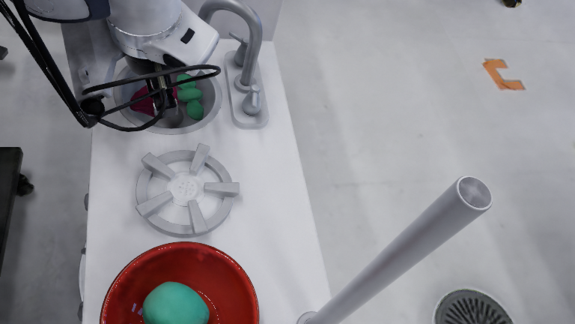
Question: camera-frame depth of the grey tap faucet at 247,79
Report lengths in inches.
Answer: 27.9

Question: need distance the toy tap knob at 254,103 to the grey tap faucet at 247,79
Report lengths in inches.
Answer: 2.9

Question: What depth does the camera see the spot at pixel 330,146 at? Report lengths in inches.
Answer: 50.4

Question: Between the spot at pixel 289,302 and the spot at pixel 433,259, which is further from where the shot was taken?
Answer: spot at pixel 433,259

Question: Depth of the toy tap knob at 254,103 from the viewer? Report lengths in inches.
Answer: 25.7

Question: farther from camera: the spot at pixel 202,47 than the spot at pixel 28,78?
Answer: no

